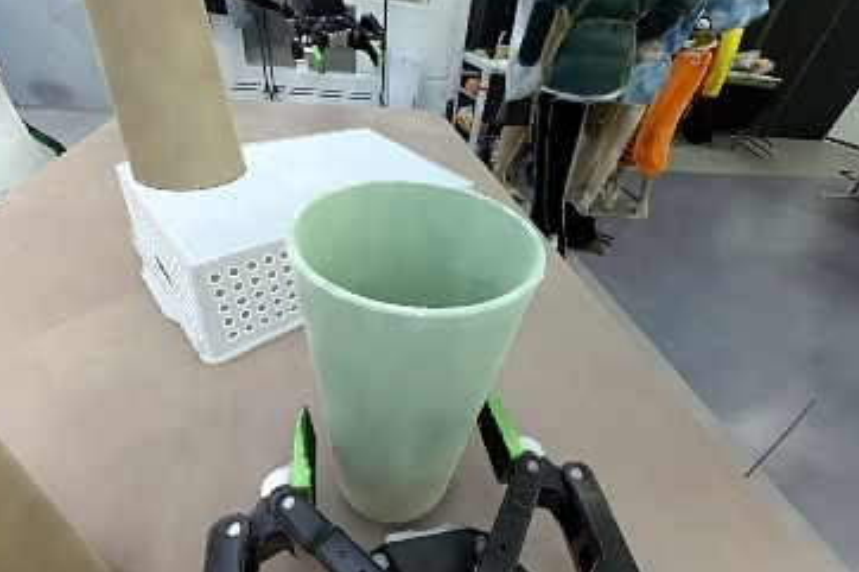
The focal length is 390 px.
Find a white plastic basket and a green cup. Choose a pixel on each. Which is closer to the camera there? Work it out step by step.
White plastic basket: pixel (295, 167), depth ≈ 37.4 cm
Green cup: pixel (383, 314), depth ≈ 10.1 cm
Comparison: 10.1 < 37.4
Answer: green cup
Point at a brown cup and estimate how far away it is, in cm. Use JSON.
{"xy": [193, 138], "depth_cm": 29.1}
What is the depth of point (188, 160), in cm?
29.6
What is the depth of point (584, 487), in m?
0.160
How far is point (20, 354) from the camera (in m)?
0.265
